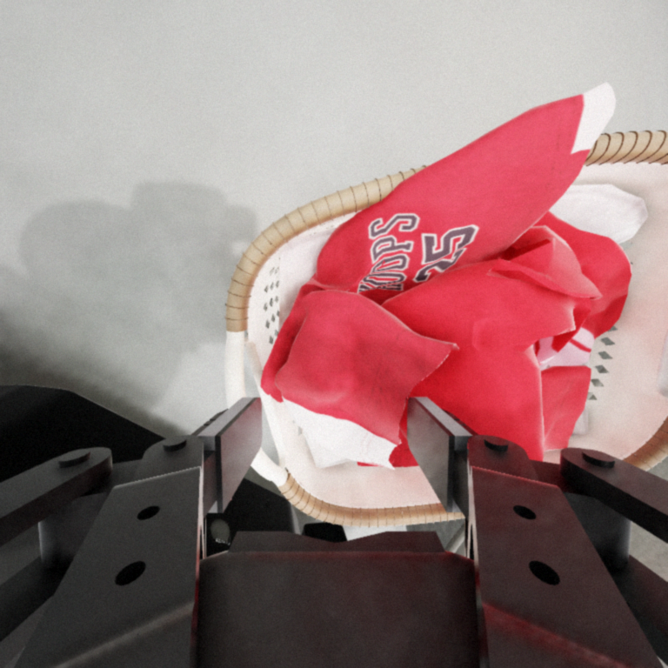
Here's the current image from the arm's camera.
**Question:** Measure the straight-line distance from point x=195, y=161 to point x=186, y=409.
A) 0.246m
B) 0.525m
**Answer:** A

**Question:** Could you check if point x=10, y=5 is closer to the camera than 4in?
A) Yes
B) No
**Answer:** B

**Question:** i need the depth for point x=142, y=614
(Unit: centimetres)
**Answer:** 2.2cm.

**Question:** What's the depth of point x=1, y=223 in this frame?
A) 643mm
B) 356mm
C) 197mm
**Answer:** C

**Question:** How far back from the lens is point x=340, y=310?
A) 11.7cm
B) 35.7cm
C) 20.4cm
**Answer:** A

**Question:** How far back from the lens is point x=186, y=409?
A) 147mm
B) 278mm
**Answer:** B

